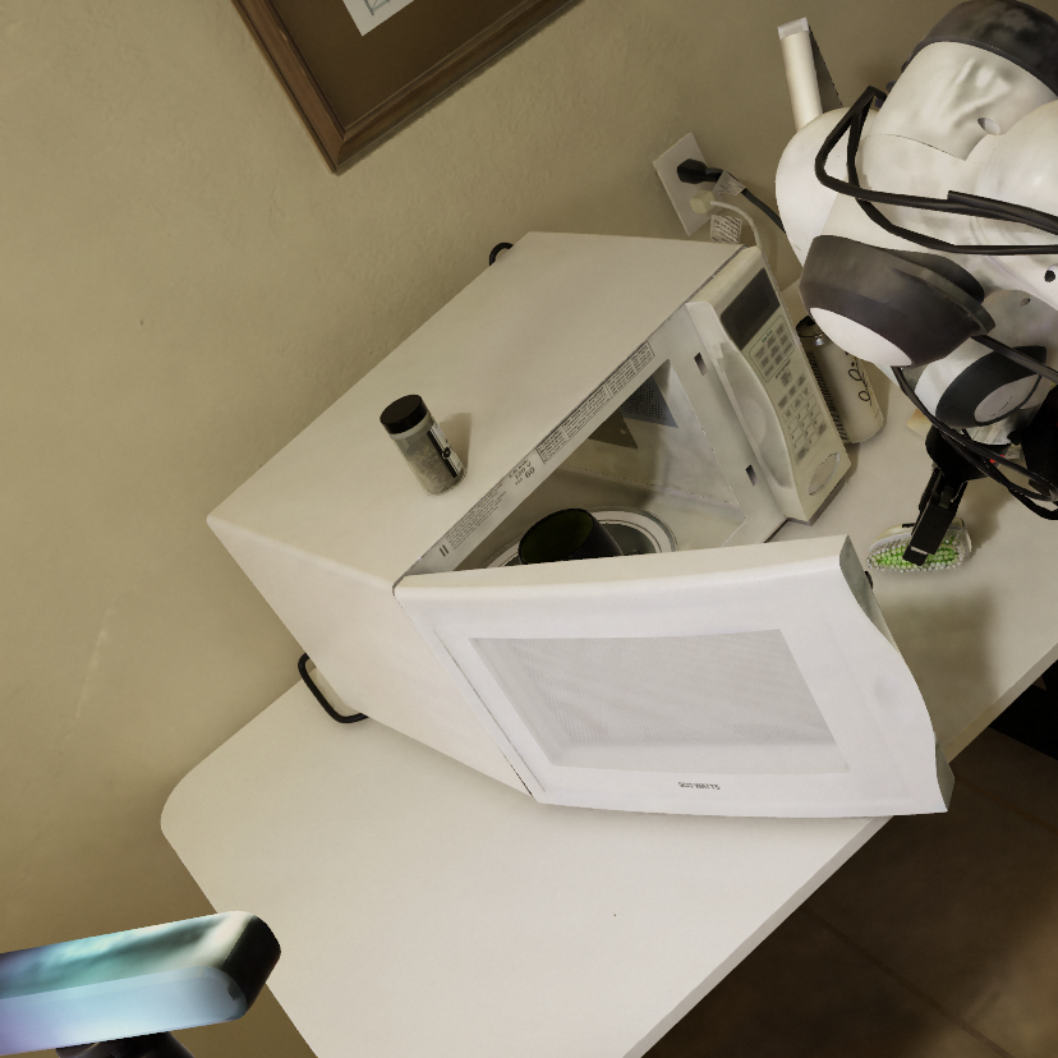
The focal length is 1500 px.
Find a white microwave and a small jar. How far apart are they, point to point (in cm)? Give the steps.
White microwave: at (399, 580), depth ≈ 133.0 cm
Small jar: at (431, 459), depth ≈ 137.9 cm
Difference across the image ≈ 11.5 cm
Depth difference = 137.9 - 133.0 = 4.9 cm
Distance = √(difference across the image² + depth difference²) = √(11.5² + 4.9²) = 12.5 cm
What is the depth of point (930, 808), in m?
1.263
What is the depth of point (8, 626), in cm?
164.1
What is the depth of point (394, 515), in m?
1.410
